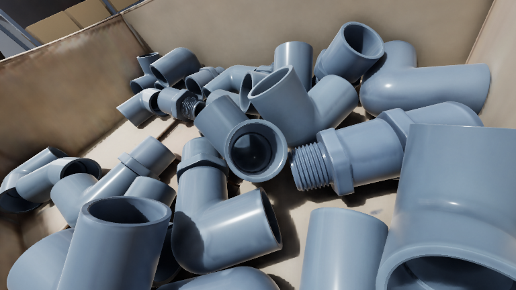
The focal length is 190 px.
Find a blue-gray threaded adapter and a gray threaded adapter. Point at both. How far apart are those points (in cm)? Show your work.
Blue-gray threaded adapter: at (344, 147), depth ≈ 7.3 cm
Gray threaded adapter: at (178, 101), depth ≈ 16.5 cm
Gap in the image plane ≈ 11.1 cm
Depth gap = 16.5 - 7.3 = 9.2 cm
Total distance = √(gap in the image plane² + depth gap²) = √(11.1² + 9.2²) = 14.4 cm
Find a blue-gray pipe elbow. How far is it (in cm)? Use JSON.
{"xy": [256, 137], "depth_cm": 11.3}
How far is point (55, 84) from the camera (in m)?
0.186
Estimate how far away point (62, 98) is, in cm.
19.2
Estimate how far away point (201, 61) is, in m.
0.212
